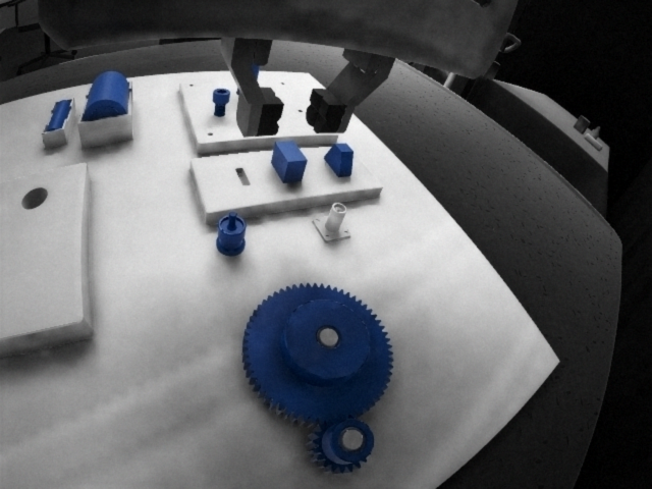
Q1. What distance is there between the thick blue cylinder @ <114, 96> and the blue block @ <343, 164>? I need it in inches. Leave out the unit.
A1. 6.5

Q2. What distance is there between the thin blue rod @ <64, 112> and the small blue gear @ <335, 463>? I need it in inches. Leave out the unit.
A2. 11.0

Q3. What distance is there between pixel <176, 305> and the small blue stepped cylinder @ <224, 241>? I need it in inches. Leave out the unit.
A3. 1.4

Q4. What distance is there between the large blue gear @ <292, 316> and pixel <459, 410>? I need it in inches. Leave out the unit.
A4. 3.6

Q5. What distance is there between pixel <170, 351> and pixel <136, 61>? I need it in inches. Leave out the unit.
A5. 14.1

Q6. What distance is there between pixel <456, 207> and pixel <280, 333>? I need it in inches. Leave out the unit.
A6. 7.4

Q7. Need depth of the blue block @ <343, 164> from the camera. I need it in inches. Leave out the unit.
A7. 7.9

